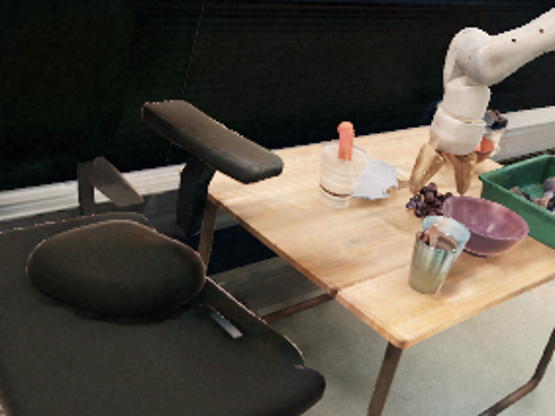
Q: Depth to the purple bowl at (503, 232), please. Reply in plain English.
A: I'd say 1.32 m.
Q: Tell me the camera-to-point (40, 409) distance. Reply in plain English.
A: Roughly 0.78 m from the viewpoint.
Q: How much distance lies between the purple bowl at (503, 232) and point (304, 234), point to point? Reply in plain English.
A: Close to 0.39 m.
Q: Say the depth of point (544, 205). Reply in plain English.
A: I'd estimate 1.48 m.
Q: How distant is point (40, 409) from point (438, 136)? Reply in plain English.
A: approx 0.83 m
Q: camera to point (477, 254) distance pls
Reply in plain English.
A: Point (477, 254) sits about 1.27 m away.
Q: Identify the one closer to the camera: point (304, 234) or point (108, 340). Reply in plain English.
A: Closer: point (108, 340)
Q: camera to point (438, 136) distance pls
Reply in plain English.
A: Roughly 1.29 m.
